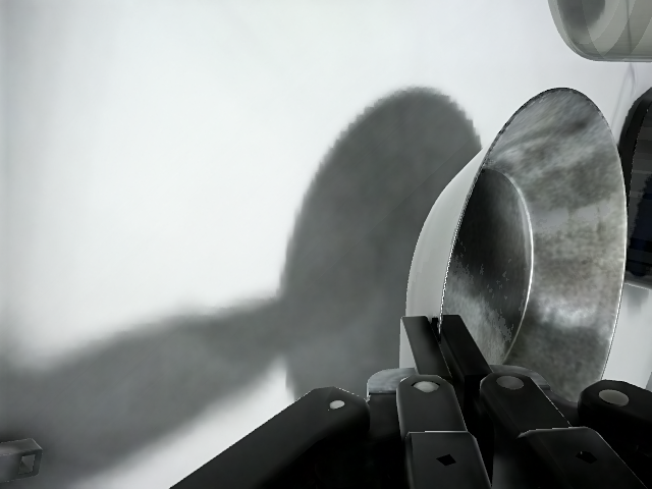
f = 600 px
The picture puts the spot at pixel (x=207, y=179) at a depth of 16 centimeters.
In this image, the depth of the spot at pixel (x=134, y=378) is roughly 16 centimeters.
The estimated depth of the spot at pixel (x=140, y=98) from the camera is 14 centimeters.
